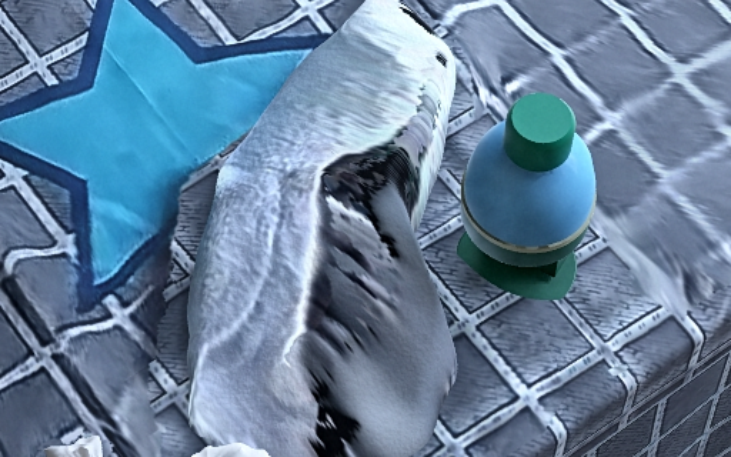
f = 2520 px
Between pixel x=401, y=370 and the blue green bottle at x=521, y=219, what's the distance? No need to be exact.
3 inches
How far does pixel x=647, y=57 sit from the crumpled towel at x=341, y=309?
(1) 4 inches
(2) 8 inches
(2) 8 inches
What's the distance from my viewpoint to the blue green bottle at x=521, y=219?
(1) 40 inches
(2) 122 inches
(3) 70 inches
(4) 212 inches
(1) 40 inches
